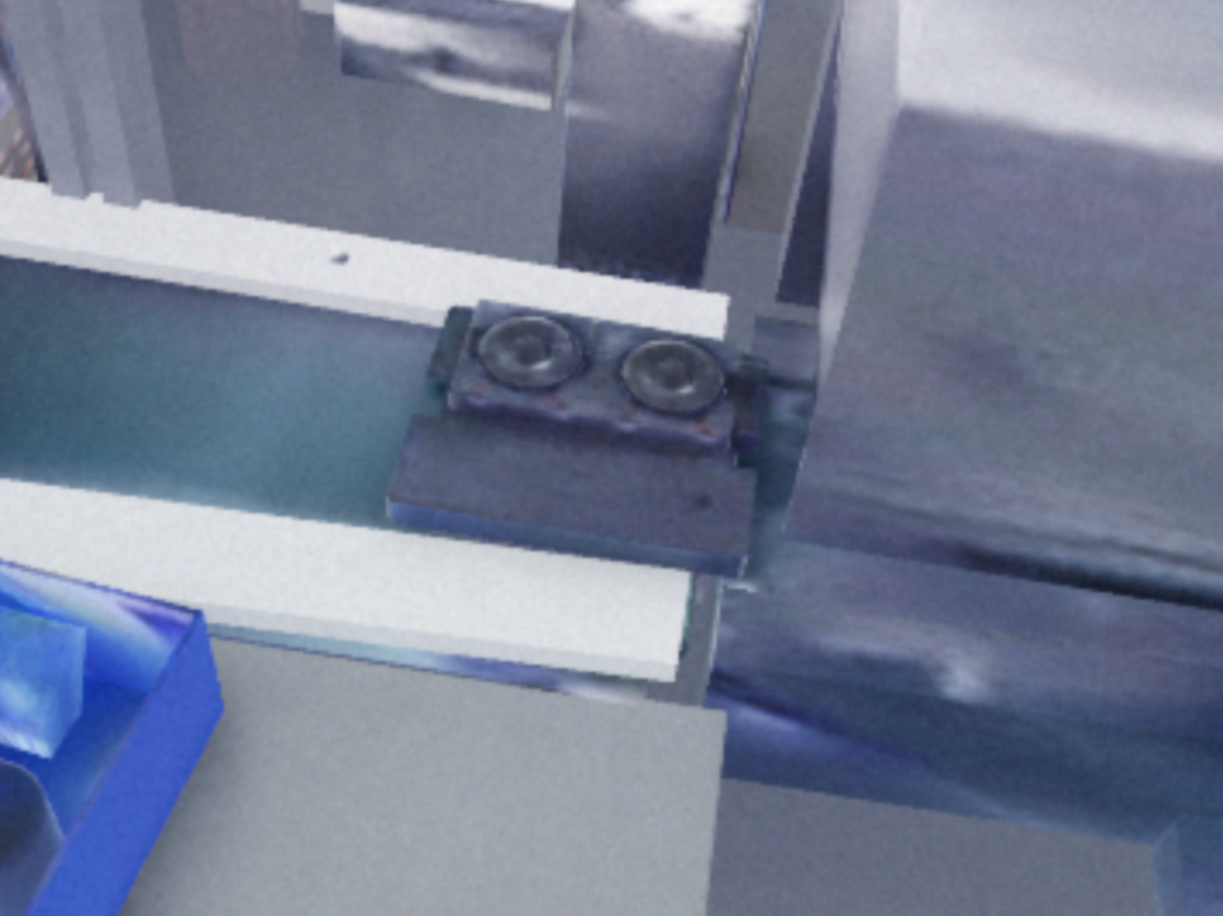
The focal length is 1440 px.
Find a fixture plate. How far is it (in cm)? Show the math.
Pixel: (518, 490)
Edge pixels: (438, 413), (733, 462)
Span in pixels = sqrt((733 - 438)^2 + (462 - 413)^2) = 299 px
Actual span: about 13.2 cm
Depth = focal length * actual span / span in pixels = 1440 * 13.2 / 299 = 63.6 cm
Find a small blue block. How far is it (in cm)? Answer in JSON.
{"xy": [22, 669], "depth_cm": 49.9}
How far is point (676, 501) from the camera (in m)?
0.62
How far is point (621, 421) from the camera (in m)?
0.63
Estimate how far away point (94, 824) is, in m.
0.46
